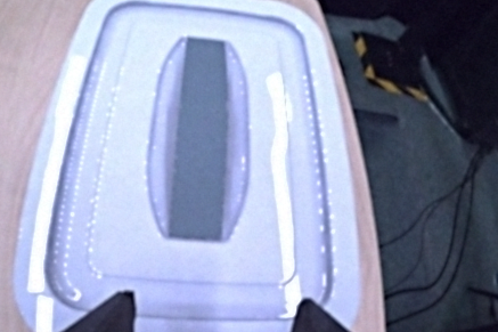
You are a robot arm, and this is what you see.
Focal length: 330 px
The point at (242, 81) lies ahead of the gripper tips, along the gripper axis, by 12 cm.
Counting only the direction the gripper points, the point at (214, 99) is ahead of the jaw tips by 9 cm.
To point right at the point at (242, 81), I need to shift 1 cm right and 5 cm up.
